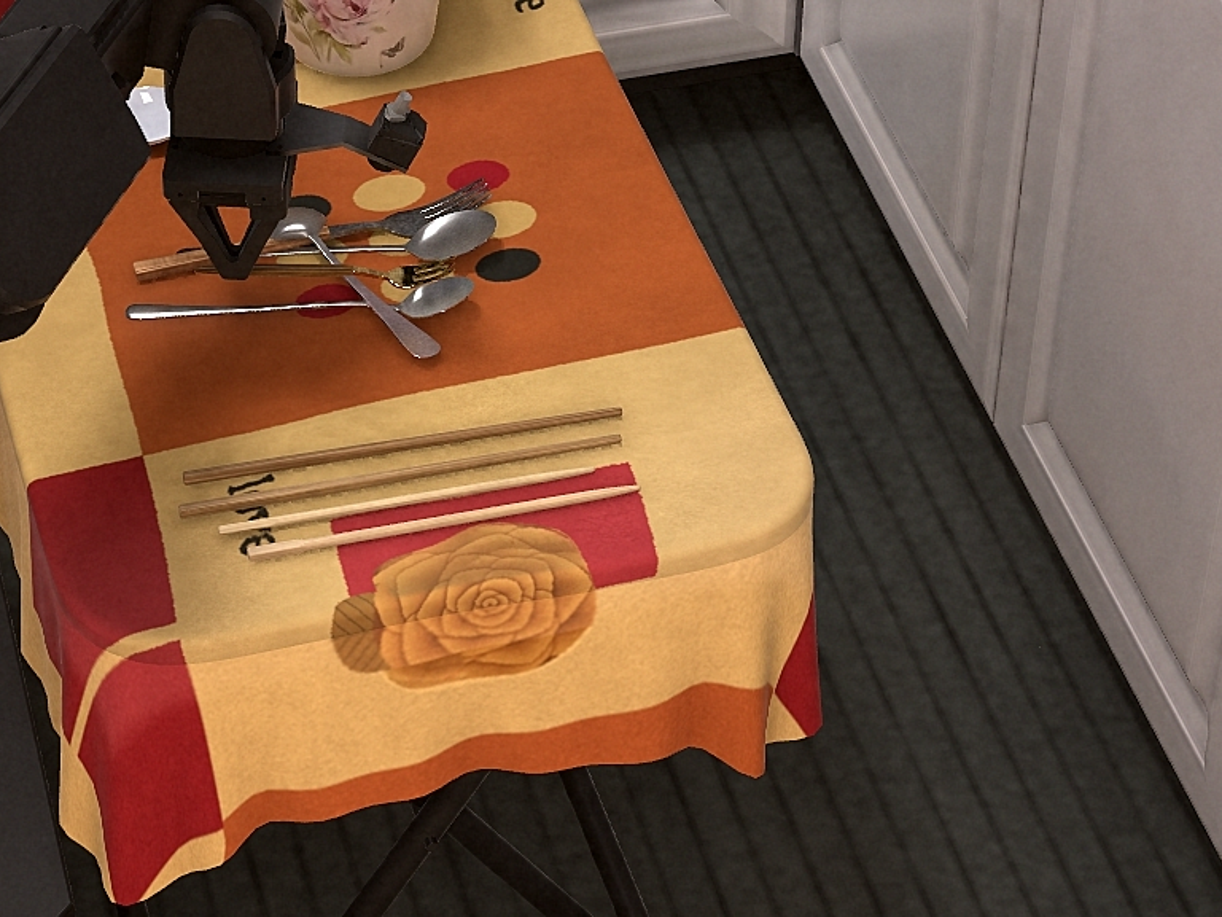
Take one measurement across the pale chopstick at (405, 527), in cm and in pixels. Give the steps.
Actual size ≈ 21.5 cm
Endpoints: (248, 554), (639, 489)
Size in the image = √((639 - 248)² + (554 - 489)²) = 396 px
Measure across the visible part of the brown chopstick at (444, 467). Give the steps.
Actual size ≈ 24.6 cm
Endpoints: (178, 512), (621, 438)
Size in the image = √((621 - 178)² + (512 - 438)²) = 449 px
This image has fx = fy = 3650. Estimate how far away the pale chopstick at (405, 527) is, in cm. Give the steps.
Distance = focal length · actual size / size in the image = 3650 · 21.5 / 396 = 198.2 cm
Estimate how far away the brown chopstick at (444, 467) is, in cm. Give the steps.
Distance = focal length · actual size / size in the image = 3650 · 24.6 / 449 = 200.0 cm
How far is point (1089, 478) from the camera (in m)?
2.479
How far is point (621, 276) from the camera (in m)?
2.112
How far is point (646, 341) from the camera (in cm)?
206.9
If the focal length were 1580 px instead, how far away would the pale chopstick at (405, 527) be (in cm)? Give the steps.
Distance = focal length · actual size / size in the image = 1580 · 21.5 / 396 = 85.8 cm
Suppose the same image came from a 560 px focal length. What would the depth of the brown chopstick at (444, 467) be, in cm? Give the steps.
Distance = focal length · actual size / size in the image = 560 · 24.6 / 449 = 30.7 cm
